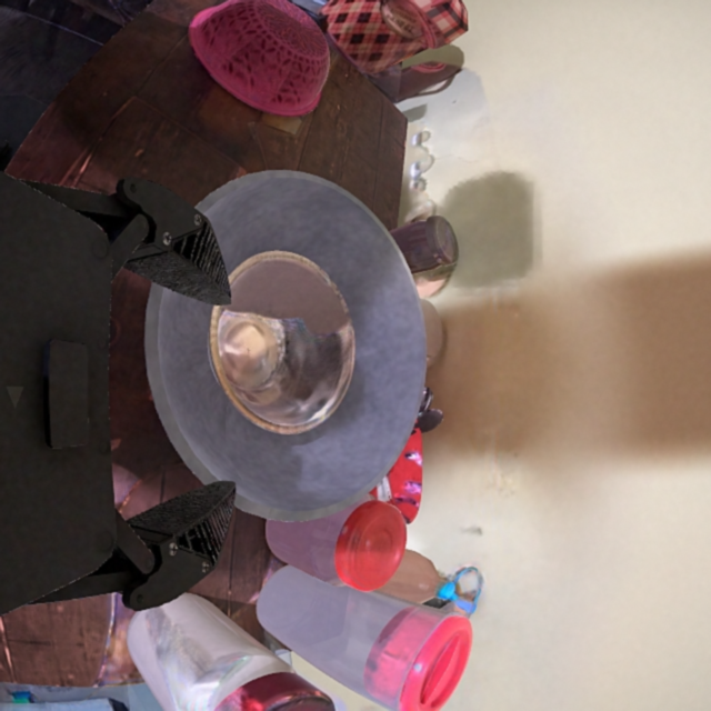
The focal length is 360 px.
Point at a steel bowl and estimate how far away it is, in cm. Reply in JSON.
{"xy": [308, 329], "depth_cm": 42.8}
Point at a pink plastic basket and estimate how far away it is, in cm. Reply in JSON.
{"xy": [232, 47], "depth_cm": 34.7}
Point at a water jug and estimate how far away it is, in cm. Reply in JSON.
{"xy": [350, 626], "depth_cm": 28.2}
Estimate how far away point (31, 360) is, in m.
0.048
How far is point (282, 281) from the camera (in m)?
0.388
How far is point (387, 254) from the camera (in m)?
0.406
